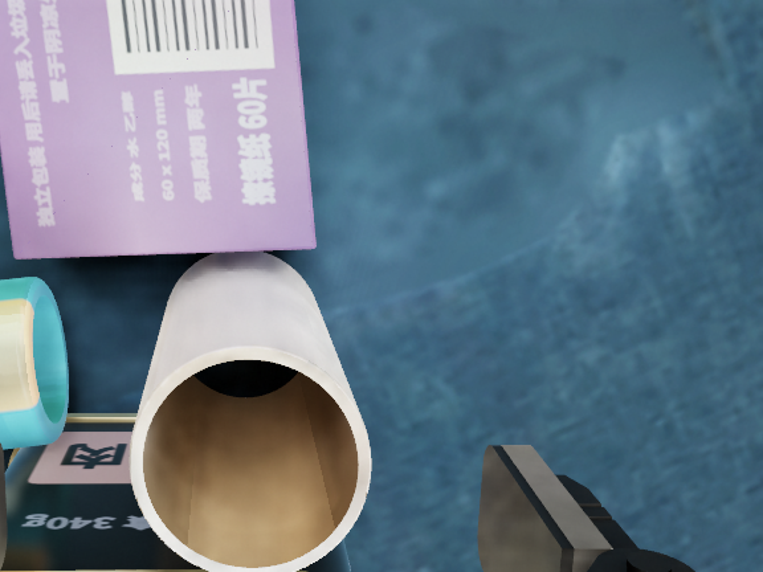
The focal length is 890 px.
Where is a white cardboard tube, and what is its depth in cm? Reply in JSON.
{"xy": [297, 507], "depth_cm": 19.2}
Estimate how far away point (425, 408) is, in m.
0.269
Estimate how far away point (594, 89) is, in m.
0.251
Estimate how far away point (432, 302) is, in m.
0.262
